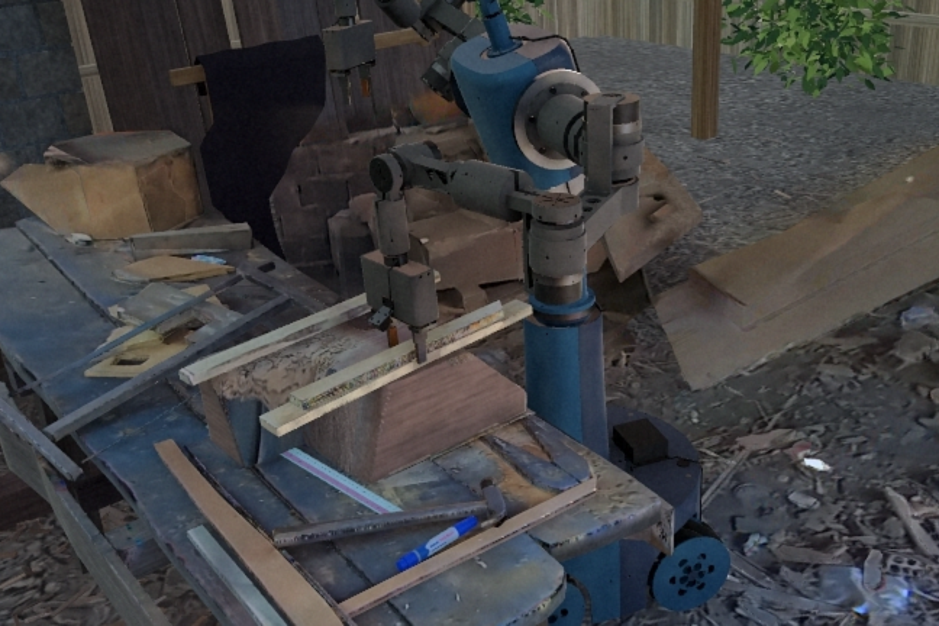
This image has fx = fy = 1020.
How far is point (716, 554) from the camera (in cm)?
213.9
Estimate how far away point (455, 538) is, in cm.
147.9
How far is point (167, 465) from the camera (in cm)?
169.2
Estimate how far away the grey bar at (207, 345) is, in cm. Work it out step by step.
Real span ~ 58.2 cm
Edges: (31, 444), (304, 292)
Span in pixels = sqrt((304 - 31)**2 + (444 - 292)**2) = 312 px
Depth = focal length * real span / span in pixels = 1020 * 58.2 / 312 = 190.3 cm
